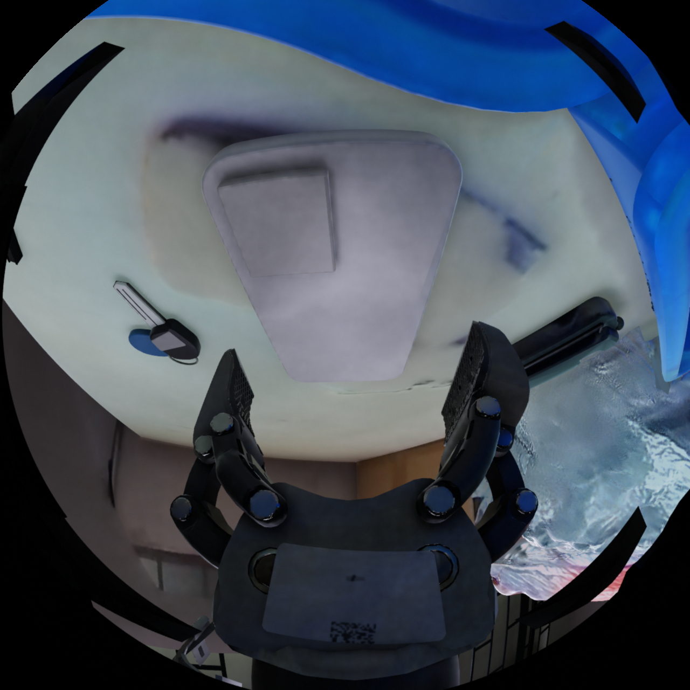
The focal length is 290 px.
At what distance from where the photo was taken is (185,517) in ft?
0.22

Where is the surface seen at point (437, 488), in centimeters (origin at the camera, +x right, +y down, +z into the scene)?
(2.2, 3.5, 6.1)

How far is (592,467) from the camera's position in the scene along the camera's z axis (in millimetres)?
172

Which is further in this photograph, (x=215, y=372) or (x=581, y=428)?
(x=581, y=428)

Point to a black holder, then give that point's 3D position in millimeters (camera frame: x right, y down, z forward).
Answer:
(569,338), at (146, -4, 148)

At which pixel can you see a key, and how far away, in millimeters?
(180,344), 158 millimeters

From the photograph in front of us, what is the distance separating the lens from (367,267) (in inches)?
4.19

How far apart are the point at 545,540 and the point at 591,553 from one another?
0.316 ft

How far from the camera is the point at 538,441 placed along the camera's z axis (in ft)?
0.77

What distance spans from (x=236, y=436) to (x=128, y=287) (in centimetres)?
10.2

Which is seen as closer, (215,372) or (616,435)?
(215,372)

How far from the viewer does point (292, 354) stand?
0.17 meters

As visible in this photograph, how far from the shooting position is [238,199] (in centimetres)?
7.2

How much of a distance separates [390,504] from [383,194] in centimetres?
8.7

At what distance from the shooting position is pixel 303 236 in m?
0.09

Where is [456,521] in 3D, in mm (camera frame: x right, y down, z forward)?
(29, 45, 61)

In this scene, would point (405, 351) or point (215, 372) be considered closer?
point (215, 372)

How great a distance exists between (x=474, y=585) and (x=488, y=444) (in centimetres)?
3.8

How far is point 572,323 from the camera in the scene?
5.54 inches

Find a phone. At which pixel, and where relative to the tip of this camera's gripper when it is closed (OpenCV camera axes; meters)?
[324, 297], offset (-0.011, -0.017, -0.013)
